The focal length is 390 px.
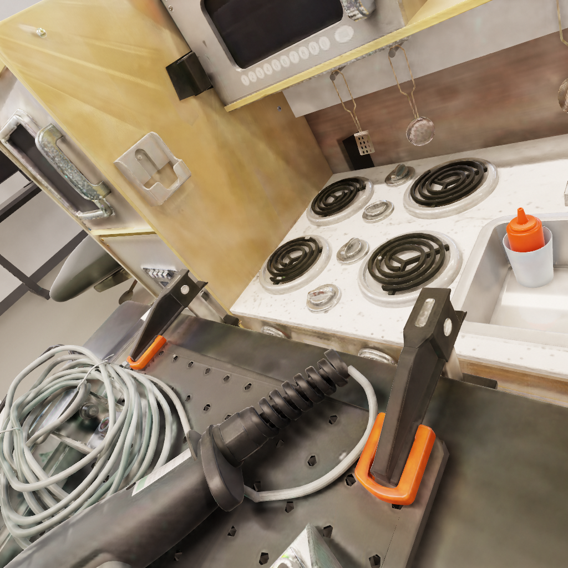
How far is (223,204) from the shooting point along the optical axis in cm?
63.2

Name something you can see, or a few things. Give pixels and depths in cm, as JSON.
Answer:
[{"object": "stove knob", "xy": [324, 291], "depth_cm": 53.2}, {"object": "hanging strainer spoon", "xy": [417, 132], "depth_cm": 58.9}, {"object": "blue-grey cup", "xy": [528, 269], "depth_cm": 44.8}, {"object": "coiled grey cable", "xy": [15, 420], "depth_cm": 28.5}]

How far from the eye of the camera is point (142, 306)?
1.577ft

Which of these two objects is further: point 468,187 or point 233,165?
point 233,165

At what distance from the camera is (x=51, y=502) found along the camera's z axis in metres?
0.254

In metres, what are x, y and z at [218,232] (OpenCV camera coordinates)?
(-0.107, -0.085, 0.628)

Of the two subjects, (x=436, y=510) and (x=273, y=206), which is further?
(x=273, y=206)

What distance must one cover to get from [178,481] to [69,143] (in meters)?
0.477

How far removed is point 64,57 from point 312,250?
41.1 centimetres

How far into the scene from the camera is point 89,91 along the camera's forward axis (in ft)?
1.573

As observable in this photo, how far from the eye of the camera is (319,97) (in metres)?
0.674

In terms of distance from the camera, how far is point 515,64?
19.96 inches

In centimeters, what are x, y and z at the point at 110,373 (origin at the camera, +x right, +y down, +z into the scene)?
(-13.5, 7.0, 30.1)

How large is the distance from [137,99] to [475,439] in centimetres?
55.1

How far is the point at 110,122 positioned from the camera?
499 millimetres

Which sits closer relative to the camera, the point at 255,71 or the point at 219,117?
the point at 255,71

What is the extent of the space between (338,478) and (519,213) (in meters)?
0.367

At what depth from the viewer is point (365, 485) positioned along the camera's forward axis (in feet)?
0.583
